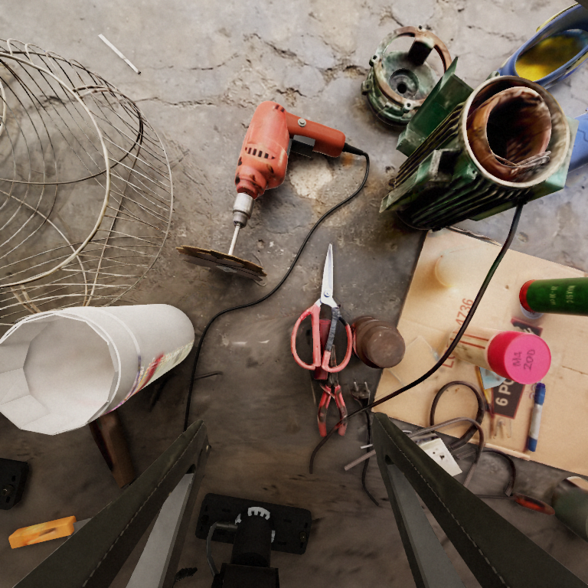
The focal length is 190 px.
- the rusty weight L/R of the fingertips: right
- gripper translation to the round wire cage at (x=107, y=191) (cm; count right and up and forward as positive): -21.9, +12.2, +21.0
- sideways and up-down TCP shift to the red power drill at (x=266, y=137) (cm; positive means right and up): -3.3, +21.4
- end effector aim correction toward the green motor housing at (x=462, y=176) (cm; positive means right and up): +20.5, +13.8
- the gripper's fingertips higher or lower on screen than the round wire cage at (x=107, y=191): lower
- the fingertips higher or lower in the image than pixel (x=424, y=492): higher
